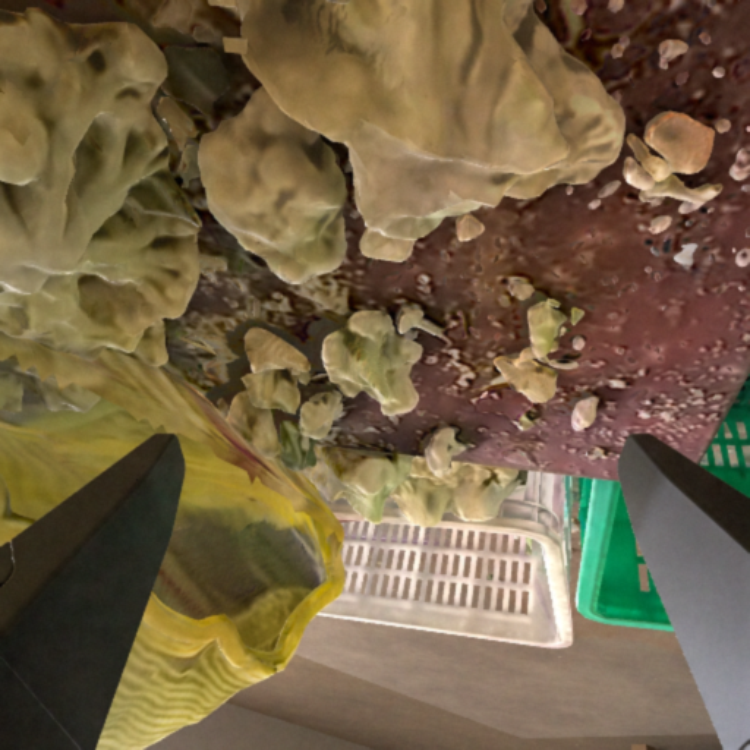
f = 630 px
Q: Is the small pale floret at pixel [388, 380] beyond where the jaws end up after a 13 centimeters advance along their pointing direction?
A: yes
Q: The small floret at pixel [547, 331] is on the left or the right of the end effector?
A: Horizontally, the small floret at pixel [547, 331] is offset from the gripper to the right.
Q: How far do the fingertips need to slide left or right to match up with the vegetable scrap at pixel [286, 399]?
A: The side-to-side move that centers the gripper on the vegetable scrap at pixel [286, 399] is 6.2 centimeters to the left.
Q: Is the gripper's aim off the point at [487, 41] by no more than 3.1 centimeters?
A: no
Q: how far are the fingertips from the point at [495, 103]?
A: Distance from the fingertips to the point at [495, 103]: 11.7 centimeters.
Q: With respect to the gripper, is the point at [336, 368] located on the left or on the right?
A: The lateral correction needed for the point at [336, 368] is to the left.
